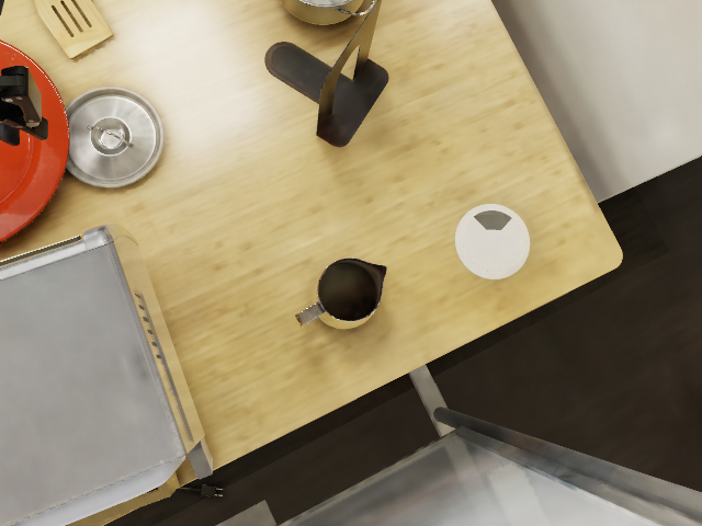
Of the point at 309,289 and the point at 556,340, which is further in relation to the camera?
the point at 556,340

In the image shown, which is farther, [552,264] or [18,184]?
[552,264]

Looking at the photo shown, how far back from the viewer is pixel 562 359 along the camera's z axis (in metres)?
1.707

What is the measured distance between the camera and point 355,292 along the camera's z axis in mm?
819

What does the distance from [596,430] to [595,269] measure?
3.186ft

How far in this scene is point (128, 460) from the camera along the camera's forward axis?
0.537 meters

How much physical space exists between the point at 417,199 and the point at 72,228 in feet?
1.303

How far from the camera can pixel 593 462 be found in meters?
0.802

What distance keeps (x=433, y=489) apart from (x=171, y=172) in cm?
59.1

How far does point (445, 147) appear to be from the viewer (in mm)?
858

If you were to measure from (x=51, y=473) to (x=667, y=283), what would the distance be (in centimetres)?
161.6

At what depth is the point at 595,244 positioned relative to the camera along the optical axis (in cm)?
86.0

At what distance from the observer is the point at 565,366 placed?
67.15 inches

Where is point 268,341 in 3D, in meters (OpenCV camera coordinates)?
(-0.094, 0.089, 0.801)

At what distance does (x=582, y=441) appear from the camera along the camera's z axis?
1.685 meters

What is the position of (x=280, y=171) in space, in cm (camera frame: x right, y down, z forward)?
(-8.3, -10.8, 83.1)

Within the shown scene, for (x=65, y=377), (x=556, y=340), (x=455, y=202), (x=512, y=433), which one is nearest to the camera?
(x=65, y=377)
